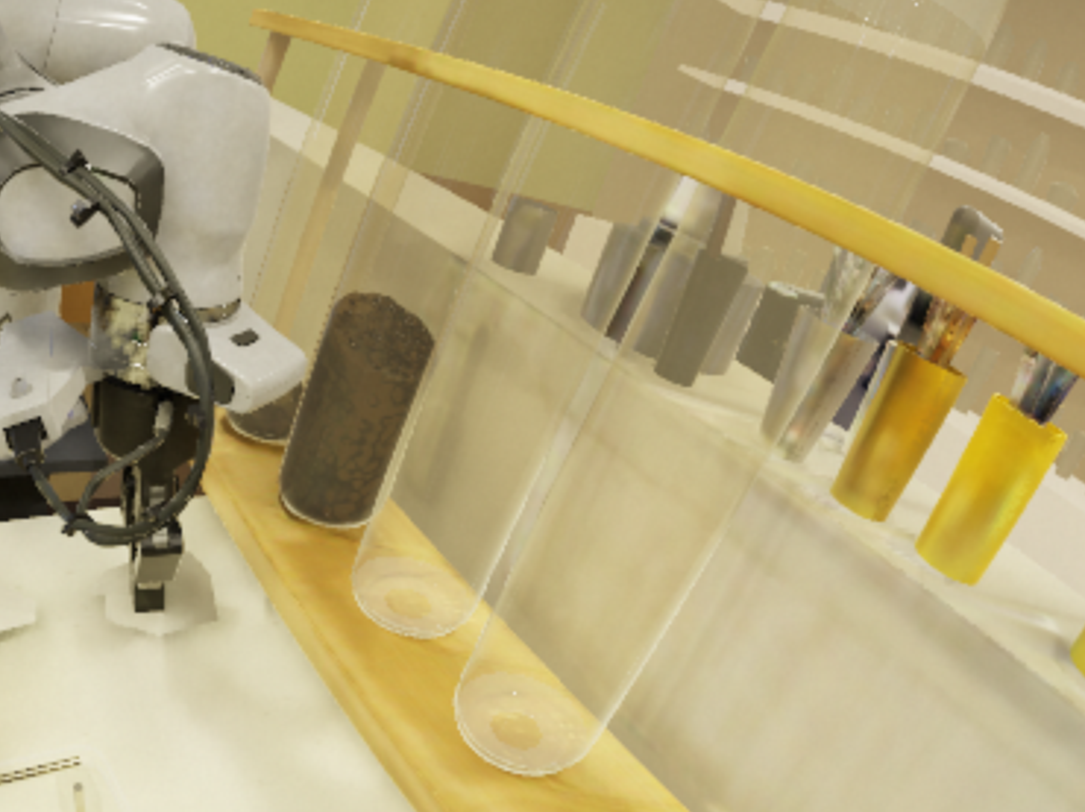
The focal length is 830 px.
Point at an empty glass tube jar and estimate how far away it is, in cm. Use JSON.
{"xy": [558, 221], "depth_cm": 43.1}
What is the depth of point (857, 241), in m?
0.28
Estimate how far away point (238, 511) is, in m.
0.61
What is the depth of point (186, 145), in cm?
35.0
